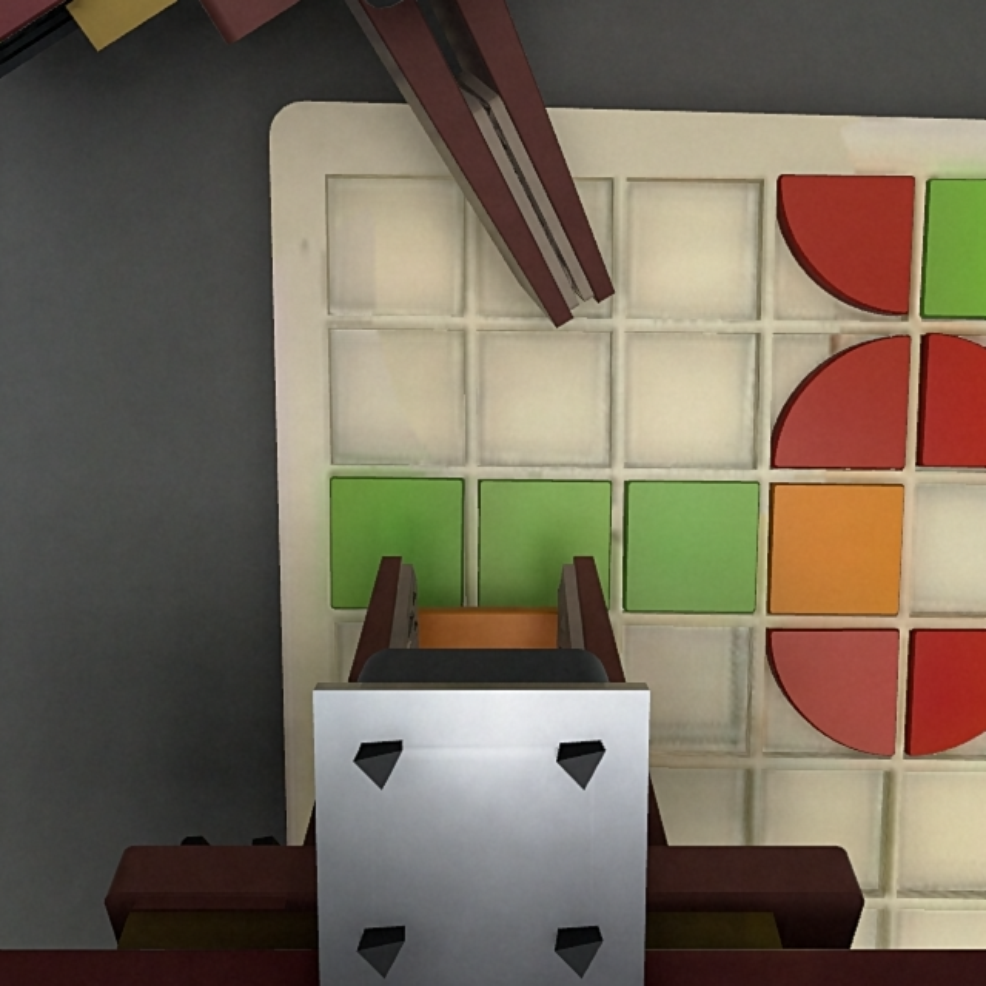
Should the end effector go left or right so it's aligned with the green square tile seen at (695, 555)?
Right.

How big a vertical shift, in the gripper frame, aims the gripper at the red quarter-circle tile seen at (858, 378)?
Estimate: 30 millimeters up.

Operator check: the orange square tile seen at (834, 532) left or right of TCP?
Right!

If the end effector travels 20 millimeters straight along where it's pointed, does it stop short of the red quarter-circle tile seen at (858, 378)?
yes

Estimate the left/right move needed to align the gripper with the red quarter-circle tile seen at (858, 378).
Approximately 72 millimeters right.

